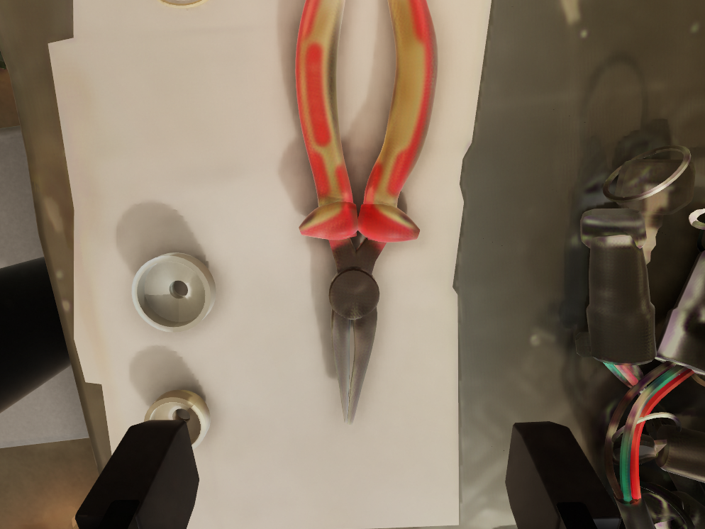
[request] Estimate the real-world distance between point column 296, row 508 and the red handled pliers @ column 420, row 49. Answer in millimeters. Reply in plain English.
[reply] About 190 millimetres, straight-line.
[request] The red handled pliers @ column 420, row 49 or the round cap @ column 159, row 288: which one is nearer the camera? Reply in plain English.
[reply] The red handled pliers is nearer.
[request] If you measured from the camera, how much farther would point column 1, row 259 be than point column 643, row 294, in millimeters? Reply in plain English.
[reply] Roughly 512 millimetres farther from the camera.
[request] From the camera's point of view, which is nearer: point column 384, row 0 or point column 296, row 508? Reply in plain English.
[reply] That's point column 384, row 0.
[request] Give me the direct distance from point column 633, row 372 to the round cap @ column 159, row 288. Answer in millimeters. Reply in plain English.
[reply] Close to 183 millimetres.
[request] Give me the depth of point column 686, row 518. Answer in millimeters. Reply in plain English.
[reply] Somewhere near 179 millimetres.
